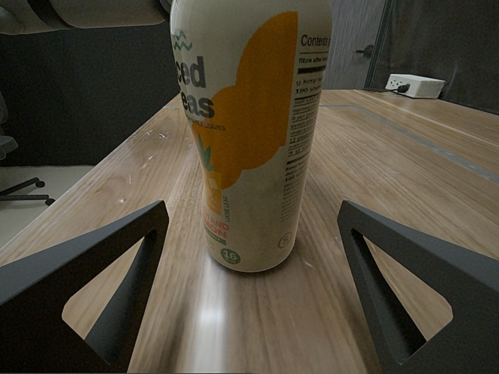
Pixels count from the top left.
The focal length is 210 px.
The left/right gap between the gripper fingers and point (175,31) measures 1.1 inches to the left.
From the end effector fingertips to point (59,23) it is 14.0 inches.
Looking down the gripper's axis, the fingertips are behind point (175,31) by 0.3 inches.
Along the gripper's pointing direction, point (181,169) lies ahead of the fingertips by 5.4 inches.
